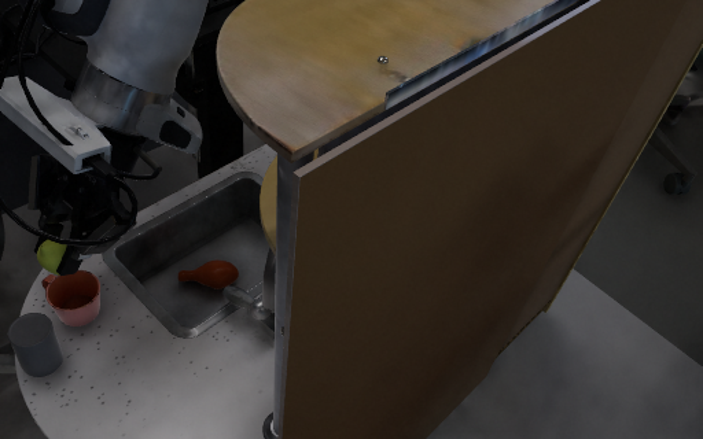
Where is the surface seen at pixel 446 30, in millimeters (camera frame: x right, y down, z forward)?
(72, -142, 502)

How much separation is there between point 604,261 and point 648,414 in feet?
1.401

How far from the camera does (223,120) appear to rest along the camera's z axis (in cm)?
120.8

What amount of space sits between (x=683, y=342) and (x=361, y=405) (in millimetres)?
1098

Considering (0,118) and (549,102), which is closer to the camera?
(549,102)

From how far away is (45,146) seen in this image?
22.94 inches

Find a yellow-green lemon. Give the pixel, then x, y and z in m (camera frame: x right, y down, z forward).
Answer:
[51,258], at (-0.316, 0.041, 0.702)

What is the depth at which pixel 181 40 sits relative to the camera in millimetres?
629

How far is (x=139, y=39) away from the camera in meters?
0.609

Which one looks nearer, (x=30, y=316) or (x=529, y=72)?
(x=529, y=72)

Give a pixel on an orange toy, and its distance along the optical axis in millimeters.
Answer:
(208, 275), 892 millimeters

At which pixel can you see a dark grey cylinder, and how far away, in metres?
[30,351], 0.684 metres

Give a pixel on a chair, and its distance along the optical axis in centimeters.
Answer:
[670, 183], 190.8 centimeters

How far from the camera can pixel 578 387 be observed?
4.765 feet

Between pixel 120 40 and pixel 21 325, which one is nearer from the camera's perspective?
pixel 120 40

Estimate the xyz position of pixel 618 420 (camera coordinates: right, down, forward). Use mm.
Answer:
(564, 425, 1409)

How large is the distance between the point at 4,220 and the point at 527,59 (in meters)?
1.419

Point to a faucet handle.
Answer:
(258,309)

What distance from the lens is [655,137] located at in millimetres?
1894

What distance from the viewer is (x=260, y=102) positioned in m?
0.415

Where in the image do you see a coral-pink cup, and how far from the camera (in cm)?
(81, 286), 78.7 cm

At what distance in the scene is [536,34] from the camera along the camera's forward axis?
1.712ft

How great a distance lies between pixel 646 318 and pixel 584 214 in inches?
21.82
